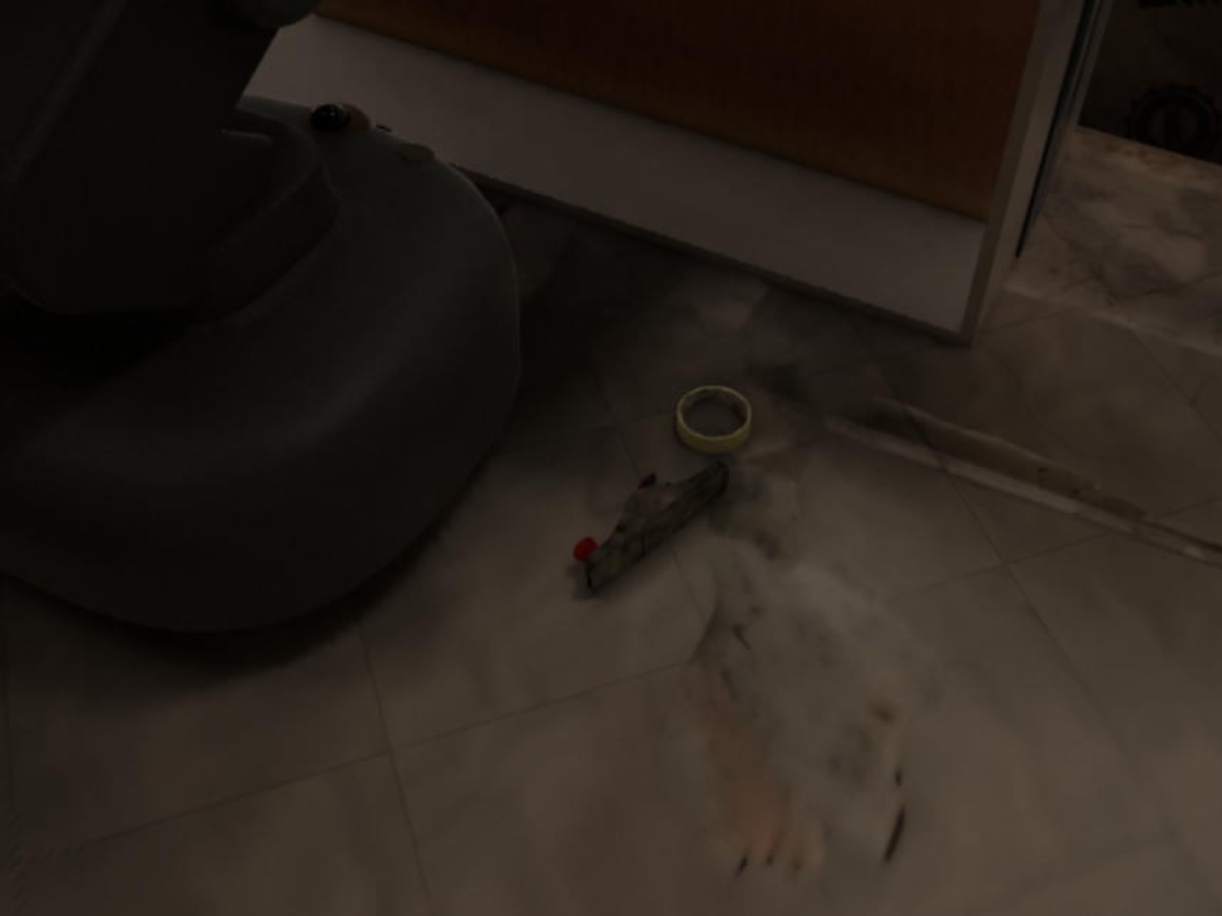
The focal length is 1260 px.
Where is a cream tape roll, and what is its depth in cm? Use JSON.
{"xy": [732, 401], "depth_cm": 144.6}
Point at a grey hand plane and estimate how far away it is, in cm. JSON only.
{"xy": [653, 512], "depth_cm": 128.3}
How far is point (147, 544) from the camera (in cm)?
104.3
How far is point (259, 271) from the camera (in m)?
1.110
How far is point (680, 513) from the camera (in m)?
1.318
